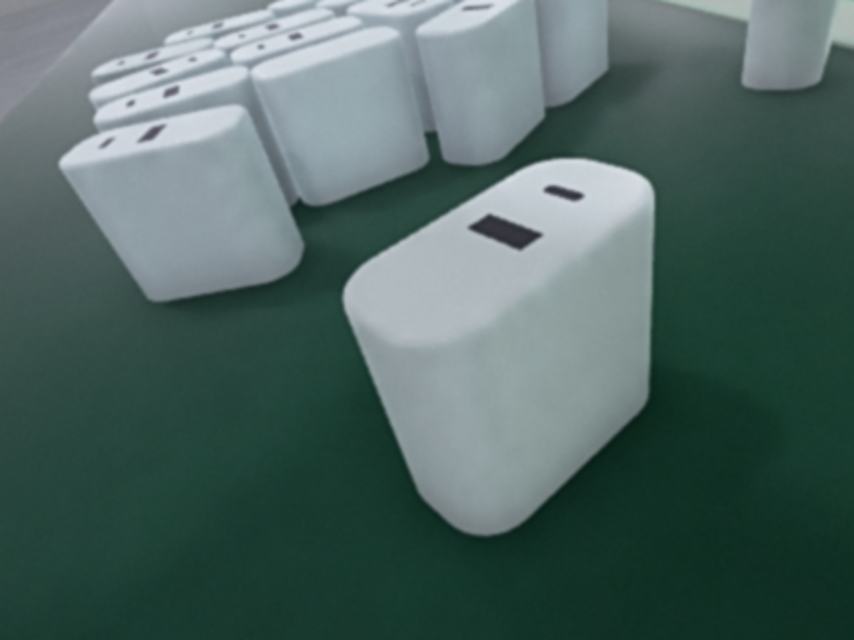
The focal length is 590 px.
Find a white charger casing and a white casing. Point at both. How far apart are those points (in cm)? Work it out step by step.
White charger casing: pixel (804, 33), depth ≈ 18.3 cm
White casing: pixel (188, 194), depth ≈ 14.6 cm
Difference across the image ≈ 18.5 cm
Depth difference = 18.3 − 14.6 = 3.7 cm
Straight-line distance = √(difference across the image² + depth difference²) = √(18.5² + 3.7²) = 18.9 cm
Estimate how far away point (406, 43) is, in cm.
20.6
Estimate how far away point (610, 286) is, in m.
0.082
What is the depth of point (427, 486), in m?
0.093
